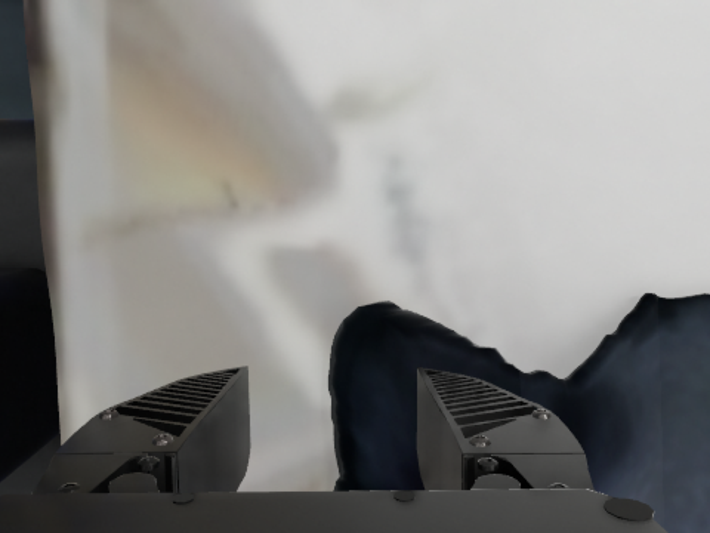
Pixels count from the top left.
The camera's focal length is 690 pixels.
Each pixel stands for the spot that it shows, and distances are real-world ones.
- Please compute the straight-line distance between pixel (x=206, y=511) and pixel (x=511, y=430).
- ~3.1 inches
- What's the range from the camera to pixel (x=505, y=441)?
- Somewhere near 5.1 inches.
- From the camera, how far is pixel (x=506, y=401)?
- The camera is 6.1 inches from pixel (x=506, y=401).
